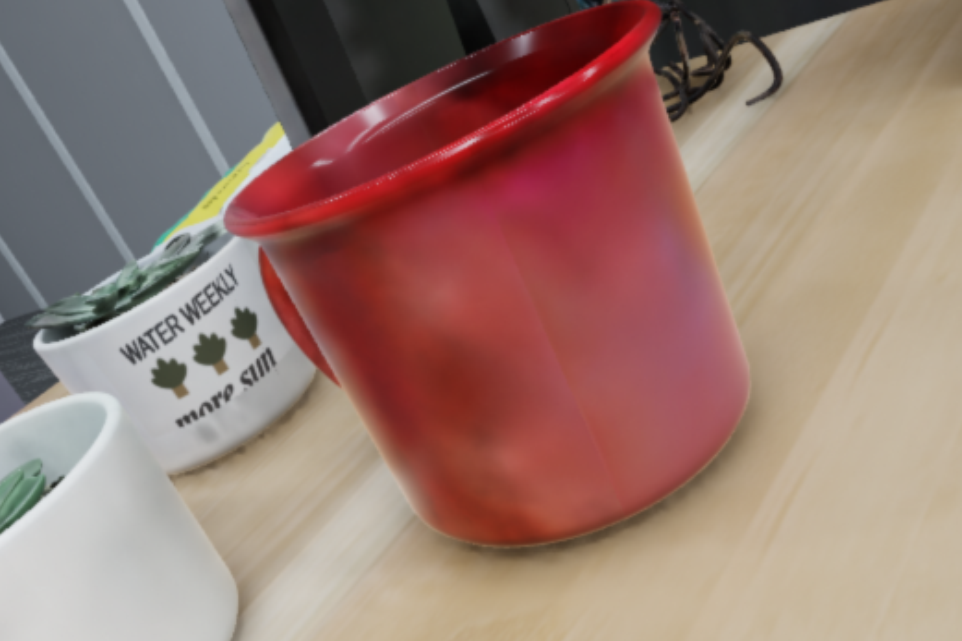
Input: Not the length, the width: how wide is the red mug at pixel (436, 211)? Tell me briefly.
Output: About 2.9 inches.
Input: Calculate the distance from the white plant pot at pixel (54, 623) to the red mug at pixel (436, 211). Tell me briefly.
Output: Straight line: 4.0 inches.
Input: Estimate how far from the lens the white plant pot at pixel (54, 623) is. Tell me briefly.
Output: 6.4 inches from the camera.
